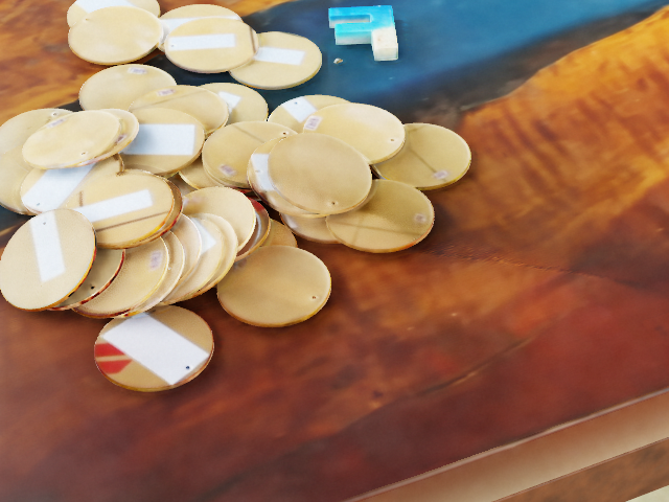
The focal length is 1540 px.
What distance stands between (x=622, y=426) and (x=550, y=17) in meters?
0.287

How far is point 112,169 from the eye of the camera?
0.731m

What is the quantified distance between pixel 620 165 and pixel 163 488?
0.288m

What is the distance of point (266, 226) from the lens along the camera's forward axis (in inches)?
27.99

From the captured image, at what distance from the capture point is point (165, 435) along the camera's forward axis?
0.629 m

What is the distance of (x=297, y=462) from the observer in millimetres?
617

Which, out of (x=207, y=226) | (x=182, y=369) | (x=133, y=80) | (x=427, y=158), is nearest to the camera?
(x=182, y=369)

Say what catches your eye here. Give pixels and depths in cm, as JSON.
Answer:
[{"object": "plain tan tag", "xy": [286, 288], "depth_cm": 68.6}, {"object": "wooden tag", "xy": [192, 50], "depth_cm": 82.5}, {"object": "tan round tag", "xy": [65, 241], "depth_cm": 68.8}]

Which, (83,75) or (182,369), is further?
(83,75)

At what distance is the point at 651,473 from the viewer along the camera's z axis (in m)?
1.344

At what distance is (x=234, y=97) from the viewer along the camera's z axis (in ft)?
2.614

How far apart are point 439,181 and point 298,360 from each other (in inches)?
5.25

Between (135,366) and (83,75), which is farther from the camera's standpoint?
(83,75)

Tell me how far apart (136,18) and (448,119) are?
18.9 centimetres

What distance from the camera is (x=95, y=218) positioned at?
698mm

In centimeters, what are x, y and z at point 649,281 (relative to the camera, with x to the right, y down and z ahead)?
(14.2, 1.4, 69.3)

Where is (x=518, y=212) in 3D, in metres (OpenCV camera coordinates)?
(0.087, -0.018, 0.730)

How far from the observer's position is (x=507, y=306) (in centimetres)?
68.2
